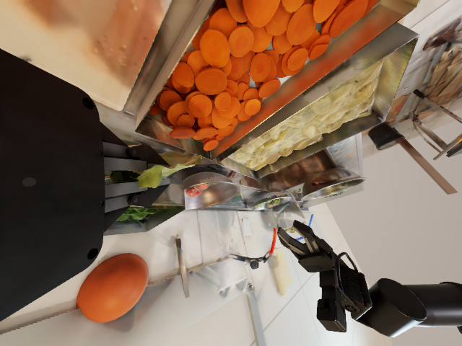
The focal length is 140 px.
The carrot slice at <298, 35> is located 25.6 cm from the end effector's fingertips.
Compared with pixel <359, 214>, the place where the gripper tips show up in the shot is higher.
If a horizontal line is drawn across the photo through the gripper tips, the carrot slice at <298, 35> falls above it.
